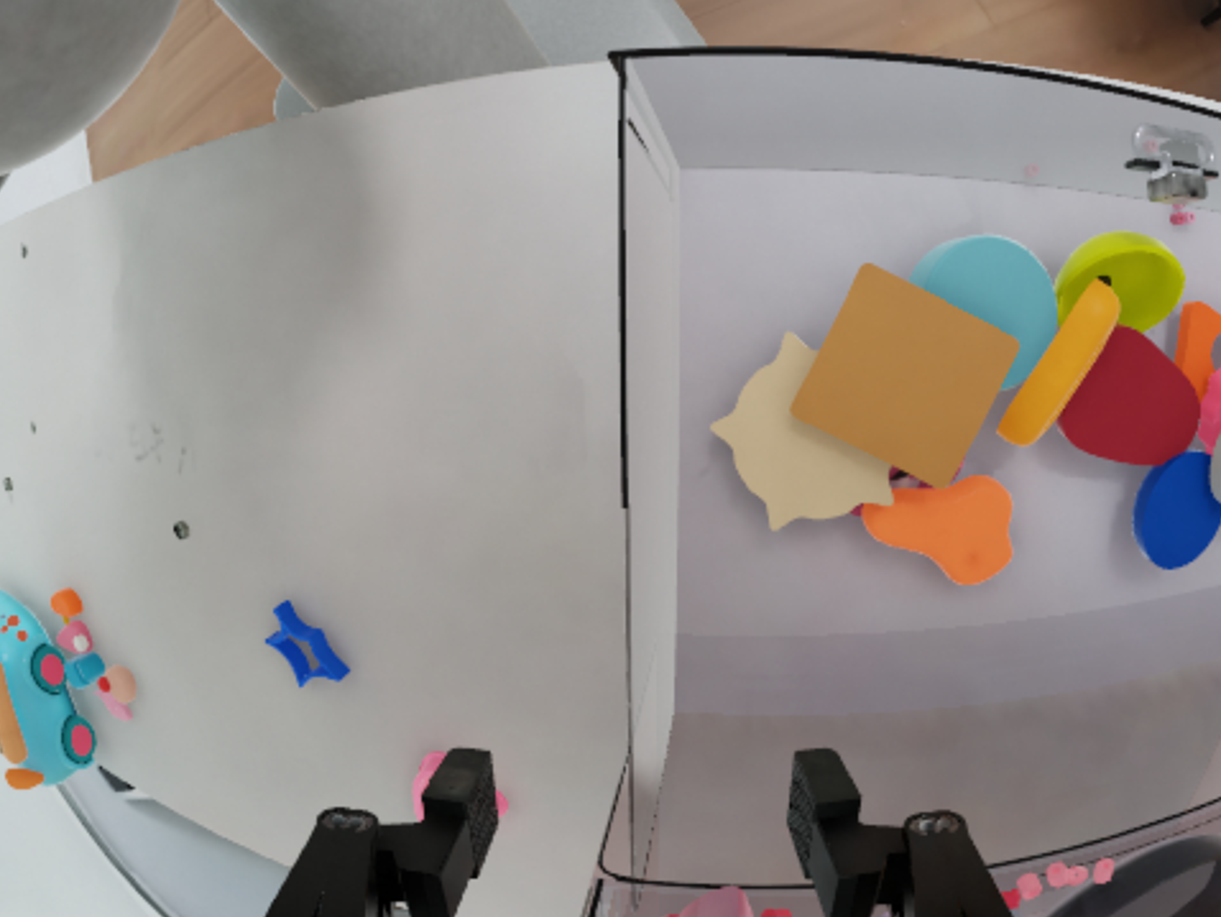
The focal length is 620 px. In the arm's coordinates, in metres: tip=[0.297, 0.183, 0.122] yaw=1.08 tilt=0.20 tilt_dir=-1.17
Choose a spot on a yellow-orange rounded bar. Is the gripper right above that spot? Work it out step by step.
Yellow-orange rounded bar: at (1074, 353)
Where the gripper would land: (691, 548)
Error right in the picture ≈ 0.127 m
Error up in the picture ≈ 0.076 m
Picture right, in the arm's axes = (cos(yaw), sin(yaw)) = (cos(1.08), sin(1.08)) = (0.471, 0.882)
Picture up, in the arm's axes = (-sin(yaw), cos(yaw)) = (-0.882, 0.471)
Move = error right · picture right + error up · picture up = 0.127 · (0.471, 0.882) + 0.076 · (-0.882, 0.471) = (-0.007, 0.148) m
Goal = tip + move = (0.297, 0.183) + (-0.007, 0.148) = (0.290, 0.331) m
Distance to move = √((-0.007)² + 0.148²) = 0.148 m
Lined up (within 0.02 m)? 0.148 ≥ 0.02, so no
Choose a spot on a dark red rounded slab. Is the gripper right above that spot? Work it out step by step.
Dark red rounded slab: at (1148, 399)
Where the gripper would land: (691, 548)
Error right in the picture ≈ 0.174 m
Error up in the picture ≈ 0.058 m
Picture right, in the arm's axes = (cos(yaw), sin(yaw)) = (cos(1.08), sin(1.08)) = (0.471, 0.882)
Picture up, in the arm's axes = (-sin(yaw), cos(yaw)) = (-0.882, 0.471)
Move = error right · picture right + error up · picture up = 0.174 · (0.471, 0.882) + 0.058 · (-0.882, 0.471) = (0.031, 0.181) m
Goal = tip + move = (0.297, 0.183) + (0.031, 0.181) = (0.328, 0.364) m
Distance to move = √(0.031² + 0.181²) = 0.184 m
Lined up (within 0.02 m)? 0.184 ≥ 0.02, so no
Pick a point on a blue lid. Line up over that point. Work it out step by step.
Blue lid: at (1186, 504)
Where the gripper would land: (691, 548)
Error right in the picture ≈ 0.205 m
Error up in the picture ≈ 0.015 m
Picture right, in the arm's axes = (cos(yaw), sin(yaw)) = (cos(1.08), sin(1.08)) = (0.471, 0.882)
Picture up, in the arm's axes = (-sin(yaw), cos(yaw)) = (-0.882, 0.471)
Move = error right · picture right + error up · picture up = 0.205 · (0.471, 0.882) + 0.015 · (-0.882, 0.471) = (0.083, 0.188) m
Goal = tip + move = (0.297, 0.183) + (0.083, 0.188) = (0.380, 0.371) m
Distance to move = √(0.083² + 0.188²) = 0.206 m
Lined up before moving (within 0.02 m)? 0.206 ≥ 0.02, so no
